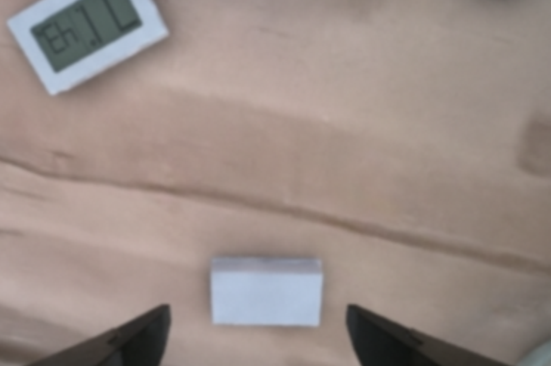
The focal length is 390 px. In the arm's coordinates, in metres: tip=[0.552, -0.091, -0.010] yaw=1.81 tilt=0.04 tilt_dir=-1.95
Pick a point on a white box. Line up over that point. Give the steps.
White box: at (240, 287)
Spot straight below the gripper: (258, 280)
Error right in the picture ≈ -0.008 m
Error up in the picture ≈ -0.004 m
Picture right, in the arm's axes = (cos(yaw), sin(yaw)) = (cos(1.81), sin(1.81)) = (-0.237, 0.972)
Picture up, in the arm's axes = (-sin(yaw), cos(yaw)) = (-0.972, -0.237)
Move = error right × picture right + error up × picture up = -0.008 × (-0.237, 0.972) + (-0.004) × (-0.972, -0.237) = (0.006, -0.007) m
Goal = tip + move = (0.552, -0.091) + (0.006, -0.007) = (0.558, -0.098) m
Length of the move = √(0.006² + (-0.007)²) = 0.009 m
Lined up before moving (within 0.02 m)? 0.009 < 0.02, so yes
